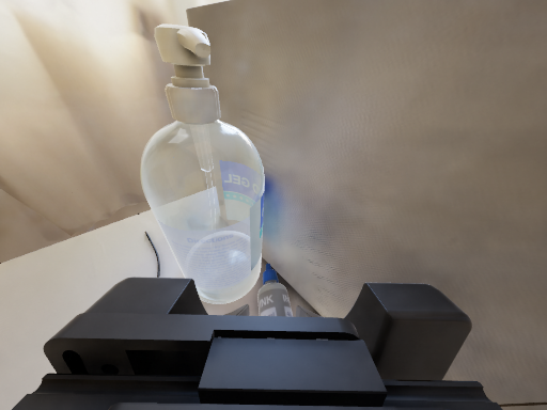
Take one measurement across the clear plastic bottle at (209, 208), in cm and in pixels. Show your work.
Physical span ≈ 8.7 cm
Edge pixels: (162, 231), (263, 182)
Span in pixels = sqrt((263 - 162)^2 + (231 - 182)^2) = 112 px
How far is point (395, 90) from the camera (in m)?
0.079
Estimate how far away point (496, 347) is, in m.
0.092
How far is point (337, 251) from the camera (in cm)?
14.7
